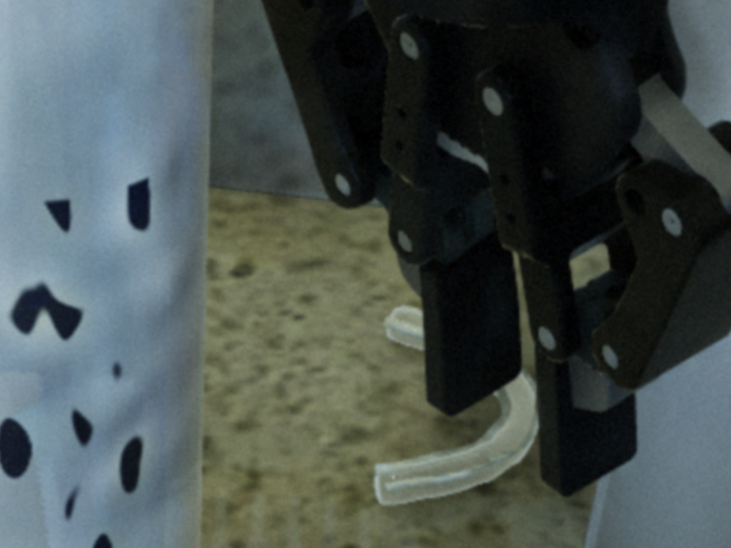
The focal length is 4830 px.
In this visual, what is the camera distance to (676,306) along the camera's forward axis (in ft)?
3.046

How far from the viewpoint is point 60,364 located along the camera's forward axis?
868mm

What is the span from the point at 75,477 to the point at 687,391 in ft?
1.025

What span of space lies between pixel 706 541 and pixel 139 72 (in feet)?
1.233

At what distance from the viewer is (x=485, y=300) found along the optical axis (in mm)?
1010

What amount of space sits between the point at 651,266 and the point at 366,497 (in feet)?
0.389

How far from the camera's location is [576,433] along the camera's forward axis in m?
0.990

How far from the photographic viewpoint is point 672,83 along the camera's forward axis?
927 millimetres

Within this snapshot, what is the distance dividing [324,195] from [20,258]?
0.912ft

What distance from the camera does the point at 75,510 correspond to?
88.5 centimetres

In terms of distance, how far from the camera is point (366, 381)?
3.479 feet

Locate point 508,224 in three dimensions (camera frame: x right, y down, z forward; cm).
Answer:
(2.8, -1.0, 95.3)

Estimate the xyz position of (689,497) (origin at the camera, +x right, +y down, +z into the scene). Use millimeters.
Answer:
(79, 55, 1180)

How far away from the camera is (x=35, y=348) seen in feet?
2.838
